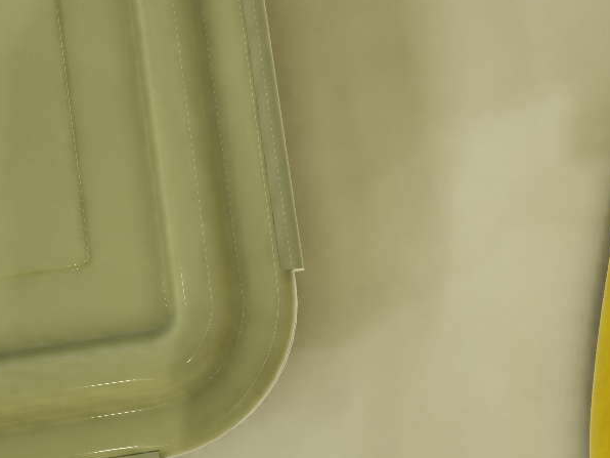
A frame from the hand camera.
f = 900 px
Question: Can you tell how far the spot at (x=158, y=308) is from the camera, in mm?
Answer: approximately 164mm

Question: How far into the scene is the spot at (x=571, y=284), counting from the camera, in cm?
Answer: approximately 22.3cm

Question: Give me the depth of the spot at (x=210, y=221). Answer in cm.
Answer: approximately 16.3cm

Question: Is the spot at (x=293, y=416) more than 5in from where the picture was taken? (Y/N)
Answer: Y

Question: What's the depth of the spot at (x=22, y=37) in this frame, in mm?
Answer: approximately 169mm

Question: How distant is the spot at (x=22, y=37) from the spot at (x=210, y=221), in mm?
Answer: approximately 50mm

